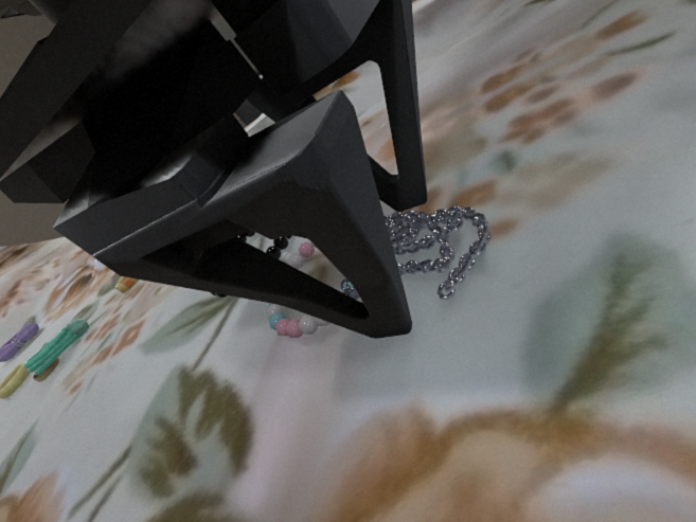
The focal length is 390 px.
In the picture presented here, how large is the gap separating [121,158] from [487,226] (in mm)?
103

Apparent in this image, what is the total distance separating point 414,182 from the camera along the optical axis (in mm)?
154

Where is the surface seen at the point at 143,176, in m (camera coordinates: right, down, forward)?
(-0.044, -0.018, 0.085)

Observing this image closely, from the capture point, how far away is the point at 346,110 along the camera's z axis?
0.06 metres

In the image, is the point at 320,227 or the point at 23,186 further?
the point at 23,186

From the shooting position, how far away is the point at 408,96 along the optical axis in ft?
0.43

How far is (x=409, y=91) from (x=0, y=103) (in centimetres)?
12.8

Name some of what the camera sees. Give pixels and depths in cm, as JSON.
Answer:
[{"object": "yellow hair tie", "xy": [15, 380], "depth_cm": 34.7}, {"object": "pastel bead bracelet", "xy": [297, 327], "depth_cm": 14.8}, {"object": "silver chain necklace", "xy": [441, 237], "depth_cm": 12.6}, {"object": "green bow hair tie", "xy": [47, 354], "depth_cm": 31.6}, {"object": "purple hair tie", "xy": [16, 344], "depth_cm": 44.6}]

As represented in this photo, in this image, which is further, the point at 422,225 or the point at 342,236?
the point at 422,225

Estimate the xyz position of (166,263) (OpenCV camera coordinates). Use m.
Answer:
(-0.040, 0.000, 0.088)

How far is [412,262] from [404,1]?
0.262 ft

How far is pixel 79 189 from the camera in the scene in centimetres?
8.7

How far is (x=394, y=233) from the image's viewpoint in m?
0.14

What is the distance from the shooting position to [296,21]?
0.241 feet

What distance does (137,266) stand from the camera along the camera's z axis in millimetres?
88

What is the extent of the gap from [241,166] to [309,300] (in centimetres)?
4.9

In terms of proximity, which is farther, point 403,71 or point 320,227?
point 403,71

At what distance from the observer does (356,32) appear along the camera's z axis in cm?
8.2
